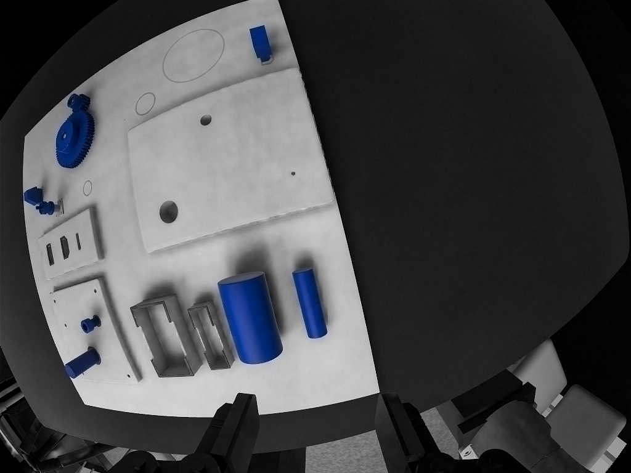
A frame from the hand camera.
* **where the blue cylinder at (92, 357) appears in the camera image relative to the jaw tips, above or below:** above
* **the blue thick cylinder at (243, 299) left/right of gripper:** left
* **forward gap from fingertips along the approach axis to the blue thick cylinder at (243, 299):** 66 millimetres
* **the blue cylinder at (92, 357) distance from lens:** 172 millimetres
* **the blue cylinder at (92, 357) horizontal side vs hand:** left
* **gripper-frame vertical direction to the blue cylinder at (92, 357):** down
